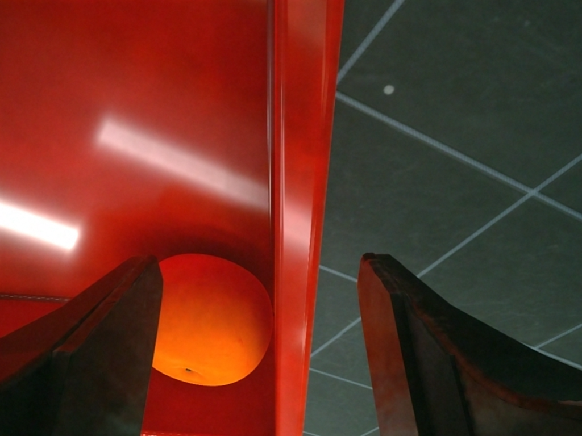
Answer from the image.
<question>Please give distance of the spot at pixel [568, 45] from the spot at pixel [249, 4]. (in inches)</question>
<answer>4.5</answer>
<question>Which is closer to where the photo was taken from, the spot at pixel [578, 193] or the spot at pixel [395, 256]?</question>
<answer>spot at pixel [578, 193]</answer>
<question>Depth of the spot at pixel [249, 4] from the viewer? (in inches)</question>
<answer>8.5</answer>
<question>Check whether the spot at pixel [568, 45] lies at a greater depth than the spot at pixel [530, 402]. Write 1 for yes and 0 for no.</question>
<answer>1</answer>
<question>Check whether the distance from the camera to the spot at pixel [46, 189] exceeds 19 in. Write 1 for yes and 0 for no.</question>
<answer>0</answer>
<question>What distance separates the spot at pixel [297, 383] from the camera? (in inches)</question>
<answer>10.8</answer>
